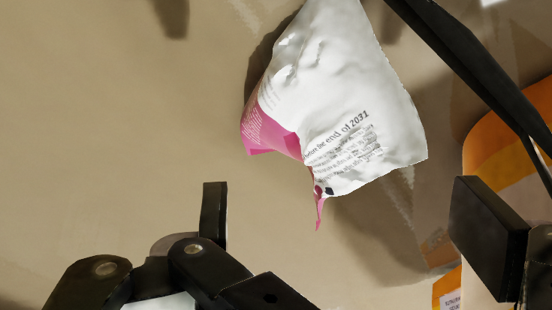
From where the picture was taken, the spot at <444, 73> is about 22.4 centimeters away.
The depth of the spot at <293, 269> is 38.6 centimeters.
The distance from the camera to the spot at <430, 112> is 24.4 centimeters.
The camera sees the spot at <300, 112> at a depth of 19.4 centimeters.
